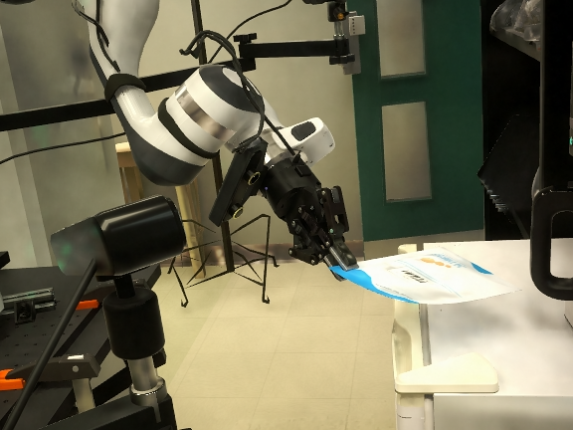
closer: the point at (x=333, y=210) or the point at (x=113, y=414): The point at (x=113, y=414)
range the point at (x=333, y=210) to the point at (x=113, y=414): 1.7 feet
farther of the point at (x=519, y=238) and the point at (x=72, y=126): The point at (x=519, y=238)
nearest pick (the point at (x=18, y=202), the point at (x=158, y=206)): The point at (x=158, y=206)
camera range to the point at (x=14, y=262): 4.5 feet
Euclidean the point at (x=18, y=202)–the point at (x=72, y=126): 0.8 feet
